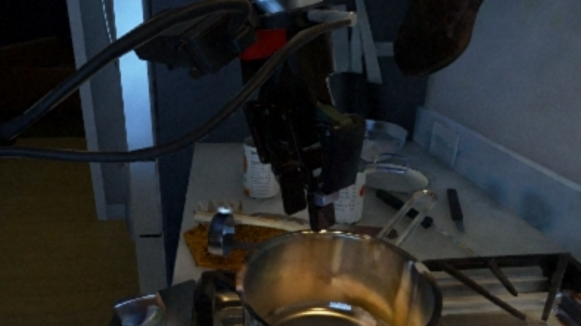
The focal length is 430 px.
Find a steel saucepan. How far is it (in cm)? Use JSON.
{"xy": [376, 314], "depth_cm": 45.5}
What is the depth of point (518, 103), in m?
0.844
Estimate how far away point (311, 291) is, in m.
0.473
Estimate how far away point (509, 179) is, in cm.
84.1
